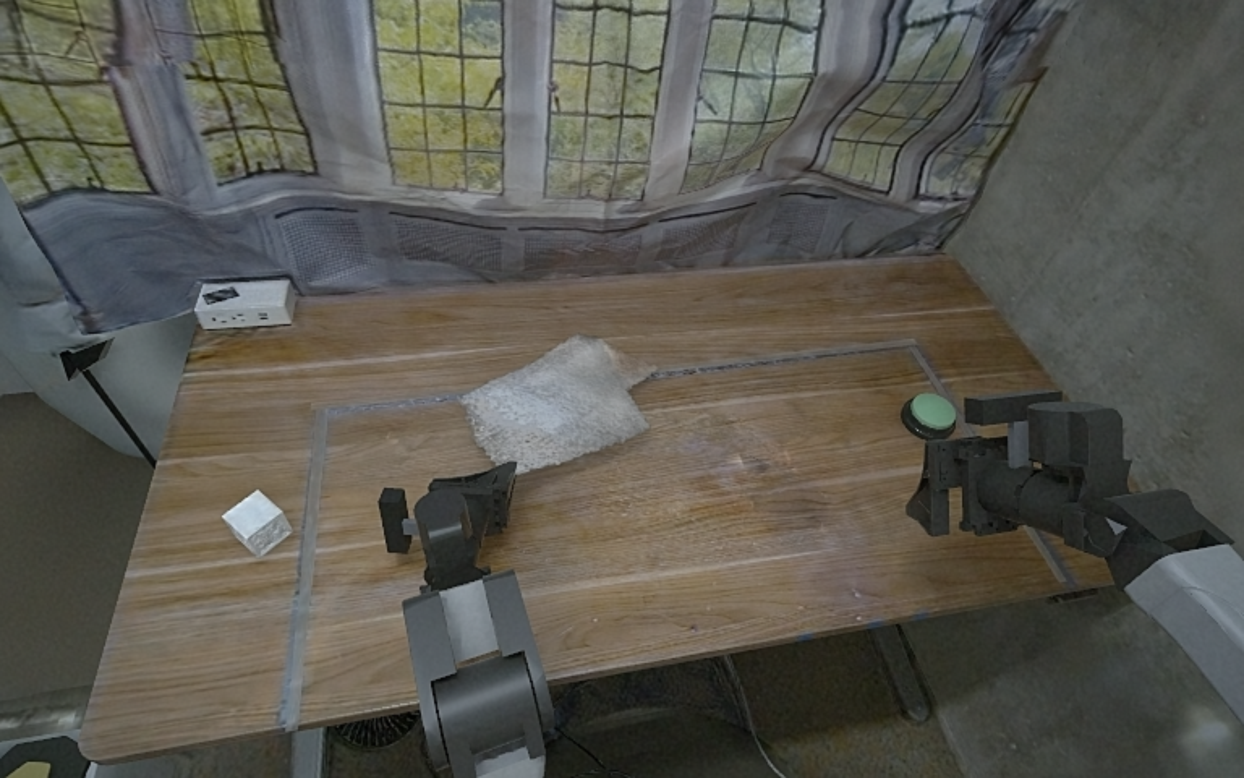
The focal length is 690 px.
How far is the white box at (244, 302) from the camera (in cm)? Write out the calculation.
Actual size ~ 8.1 cm
Edges: (244, 282), (246, 328)
Apparent size = sqrt((246 - 244)**2 + (328 - 282)**2) = 46 px
Distance from the camera = focal length * actual size / apparent size = 690 * 8.1 / 46 = 121.5 cm
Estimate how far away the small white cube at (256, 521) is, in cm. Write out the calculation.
Actual size ~ 7.1 cm
Edges: (241, 502), (275, 545)
Apparent size = sqrt((275 - 241)**2 + (545 - 502)**2) = 55 px
Distance from the camera = focal length * actual size / apparent size = 690 * 7.1 / 55 = 89.1 cm
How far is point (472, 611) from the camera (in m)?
0.568
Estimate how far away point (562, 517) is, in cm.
98.8
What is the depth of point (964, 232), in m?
1.460
